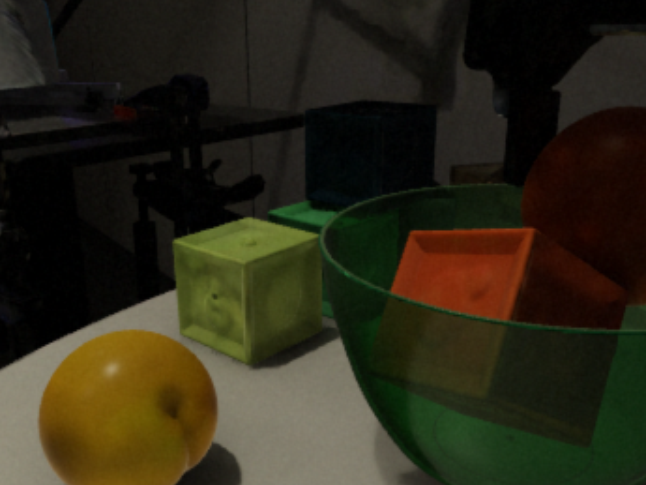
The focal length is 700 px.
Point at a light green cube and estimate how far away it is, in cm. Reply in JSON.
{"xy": [246, 304], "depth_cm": 32.2}
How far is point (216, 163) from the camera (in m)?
0.67
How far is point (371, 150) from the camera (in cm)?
37.6
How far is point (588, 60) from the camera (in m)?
1.03
